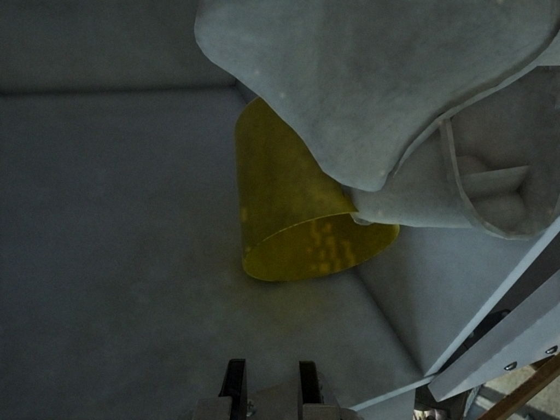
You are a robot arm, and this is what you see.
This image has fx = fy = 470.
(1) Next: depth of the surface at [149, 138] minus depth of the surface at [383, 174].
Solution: Around 15.1 centimeters deeper.
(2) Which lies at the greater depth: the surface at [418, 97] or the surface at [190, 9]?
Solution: The surface at [190, 9] is deeper.
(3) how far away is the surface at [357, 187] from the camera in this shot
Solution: Somewhere near 18.1 centimeters.
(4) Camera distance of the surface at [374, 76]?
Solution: I'd say 14.4 centimeters.
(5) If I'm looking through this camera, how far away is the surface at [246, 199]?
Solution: I'd say 21.9 centimeters.
